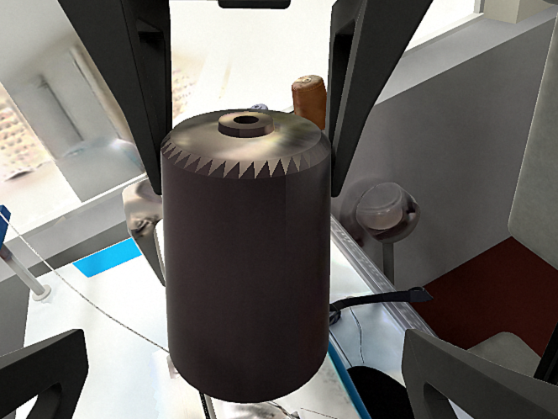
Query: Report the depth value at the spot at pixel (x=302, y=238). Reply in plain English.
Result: The spot at pixel (x=302, y=238) has a depth from the camera of 13.3 cm.
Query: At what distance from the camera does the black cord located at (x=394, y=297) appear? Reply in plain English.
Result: Looking through the camera, the black cord located at (x=394, y=297) is about 53.3 cm away.
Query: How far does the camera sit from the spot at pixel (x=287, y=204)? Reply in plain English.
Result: From the lens, the spot at pixel (x=287, y=204) is about 12.4 cm away.
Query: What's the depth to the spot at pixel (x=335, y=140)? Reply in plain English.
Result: From the viewpoint of this photo, the spot at pixel (x=335, y=140) is 13.9 cm away.
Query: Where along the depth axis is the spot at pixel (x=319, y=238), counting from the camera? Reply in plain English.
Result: In this image, the depth of the spot at pixel (x=319, y=238) is roughly 14.1 cm.
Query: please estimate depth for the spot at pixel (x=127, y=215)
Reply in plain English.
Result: The distance between the lens and the spot at pixel (x=127, y=215) is 44.3 cm.
